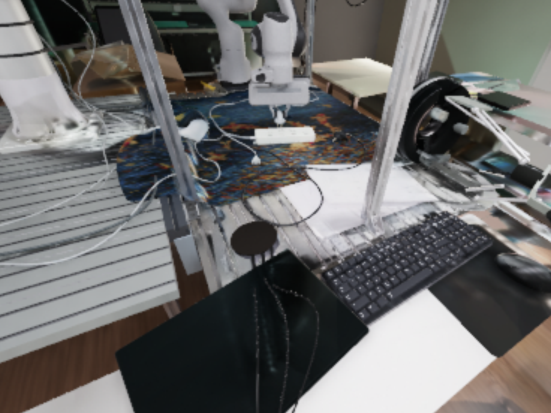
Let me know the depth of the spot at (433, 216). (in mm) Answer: 634 millimetres
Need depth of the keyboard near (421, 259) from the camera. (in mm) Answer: 537 millimetres
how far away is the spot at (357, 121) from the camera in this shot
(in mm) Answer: 1120 millimetres
